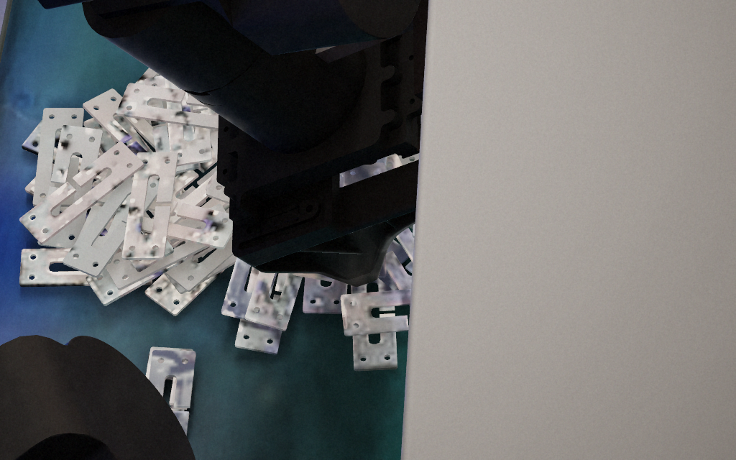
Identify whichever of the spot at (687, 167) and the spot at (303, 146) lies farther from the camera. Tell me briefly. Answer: The spot at (303, 146) lies farther out.
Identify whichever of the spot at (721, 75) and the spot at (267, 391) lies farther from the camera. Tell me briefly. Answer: The spot at (267, 391) lies farther out.
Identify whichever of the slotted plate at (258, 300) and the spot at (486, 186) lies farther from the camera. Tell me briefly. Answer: The slotted plate at (258, 300) lies farther out.
